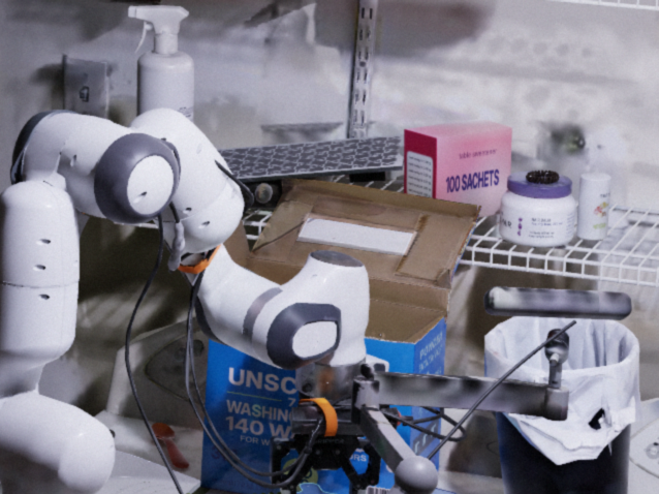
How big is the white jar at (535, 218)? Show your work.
True size: about 10.1 cm
Edge pixels: (500, 216), (574, 222)
Size in the image = sqrt((574 - 500)^2 + (222 - 216)^2) = 74 px
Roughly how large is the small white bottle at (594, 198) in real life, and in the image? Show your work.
True size: about 9.2 cm
Edge pixels: (591, 239), (596, 172)
Size in the image = sqrt((596 - 591)^2 + (239 - 172)^2) = 67 px
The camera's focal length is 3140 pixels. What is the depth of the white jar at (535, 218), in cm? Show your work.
Distance from the camera = focal length * true size / size in the image = 3140 * 10.1 / 74 = 428.6 cm
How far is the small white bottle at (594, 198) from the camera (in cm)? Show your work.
Distance from the camera = focal length * true size / size in the image = 3140 * 9.2 / 67 = 431.2 cm
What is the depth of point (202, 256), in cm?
385.8
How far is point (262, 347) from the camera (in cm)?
385.2
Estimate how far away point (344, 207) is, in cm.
434.1
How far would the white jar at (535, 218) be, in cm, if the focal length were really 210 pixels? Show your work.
Distance from the camera = focal length * true size / size in the image = 210 * 10.1 / 74 = 28.7 cm
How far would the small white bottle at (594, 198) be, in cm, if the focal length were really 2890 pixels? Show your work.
Distance from the camera = focal length * true size / size in the image = 2890 * 9.2 / 67 = 396.8 cm
